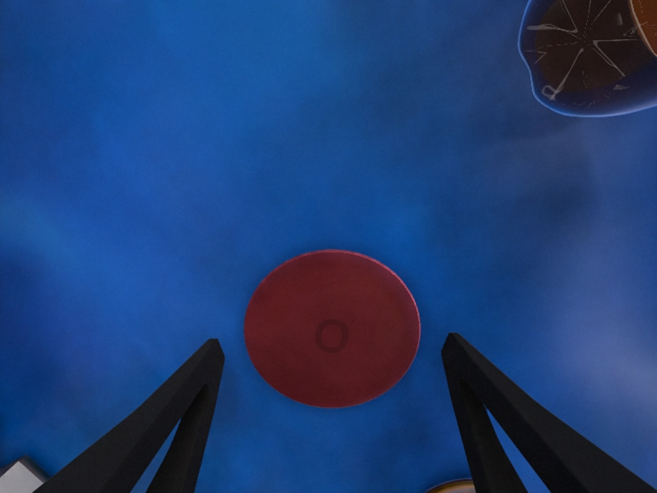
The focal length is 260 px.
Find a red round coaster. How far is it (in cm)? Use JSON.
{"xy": [300, 314], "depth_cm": 12.9}
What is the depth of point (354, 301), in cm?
12.7
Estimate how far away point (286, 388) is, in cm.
14.0
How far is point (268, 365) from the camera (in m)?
0.136
